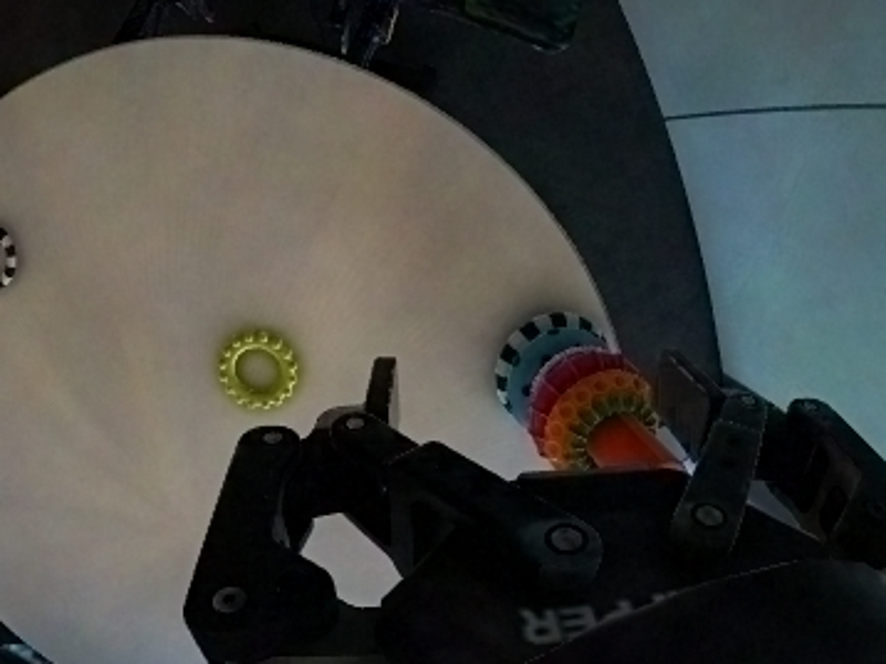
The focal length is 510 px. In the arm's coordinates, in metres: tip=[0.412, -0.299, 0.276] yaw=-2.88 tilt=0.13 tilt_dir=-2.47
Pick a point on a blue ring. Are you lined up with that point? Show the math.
Blue ring: pixel (523, 380)
Going straight down, the gripper lands at: (431, 252)
Offset right in the image ≈ 0.062 m
Offset up in the image ≈ -0.092 m
Image right, in the arm's axes = (cos(yaw), sin(yaw)) = (cos(-2.88), sin(-2.88)) = (-0.966, -0.259)
Image up, in the arm's axes = (-sin(yaw), cos(yaw)) = (0.259, -0.966)
Move = offset right × image right + offset up × image up = 0.062 × (-0.966, -0.259) + (-0.092) × (0.259, -0.966) = (-0.084, 0.073) m
New position = tip + move = (0.412, -0.299) + (-0.084, 0.073) = (0.328, -0.226) m
Distance to move = √((-0.084)² + 0.073²) = 0.111 m
Lined up (within 0.02 m)? 0.111 ≥ 0.02, so no
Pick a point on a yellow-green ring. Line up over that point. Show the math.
Yellow-green ring: pixel (226, 362)
Going straight down, the gripper lands at: (431, 252)
Offset right in the image ≈ -0.172 m
Offset up in the image ≈ -0.079 m
Image right, in the arm's axes = (cos(yaw), sin(yaw)) = (cos(-2.88), sin(-2.88)) = (-0.966, -0.259)
Image up, in the arm's axes = (-sin(yaw), cos(yaw)) = (0.259, -0.966)
Move = offset right × image right + offset up × image up = -0.172 × (-0.966, -0.259) + (-0.079) × (0.259, -0.966) = (0.146, 0.121) m
New position = tip + move = (0.412, -0.299) + (0.146, 0.121) = (0.558, -0.178) m
Distance to move = √(0.146² + 0.121²) = 0.190 m
Lined up already (within 0.02 m)? 0.190 ≥ 0.02, so no
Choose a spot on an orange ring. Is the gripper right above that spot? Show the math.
Orange ring: pixel (570, 412)
Going straight down, the gripper lands at: (431, 252)
Offset right in the image ≈ 0.072 m
Offset up in the image ≈ -0.086 m
Image right, in the arm's axes = (cos(yaw), sin(yaw)) = (cos(-2.88), sin(-2.88)) = (-0.966, -0.259)
Image up, in the arm's axes = (-sin(yaw), cos(yaw)) = (0.259, -0.966)
Move = offset right × image right + offset up × image up = 0.072 × (-0.966, -0.259) + (-0.086) × (0.259, -0.966) = (-0.092, 0.064) m
New position = tip + move = (0.412, -0.299) + (-0.092, 0.064) = (0.320, -0.235) m
Distance to move = √((-0.092)² + 0.064²) = 0.112 m
Lined up (within 0.02 m)? 0.112 ≥ 0.02, so no
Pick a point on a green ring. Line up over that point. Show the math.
Green ring: pixel (590, 419)
Going straight down, the gripper lands at: (431, 252)
Offset right in the image ≈ 0.083 m
Offset up in the image ≈ -0.088 m
Image right, in the arm's axes = (cos(yaw), sin(yaw)) = (cos(-2.88), sin(-2.88)) = (-0.966, -0.259)
Image up, in the arm's axes = (-sin(yaw), cos(yaw)) = (0.259, -0.966)
Move = offset right × image right + offset up × image up = 0.083 × (-0.966, -0.259) + (-0.088) × (0.259, -0.966) = (-0.103, 0.064) m
New position = tip + move = (0.412, -0.299) + (-0.103, 0.064) = (0.309, -0.235) m
Distance to move = √((-0.103)² + 0.064²) = 0.121 m
Lined up already (within 0.02 m)? 0.121 ≥ 0.02, so no
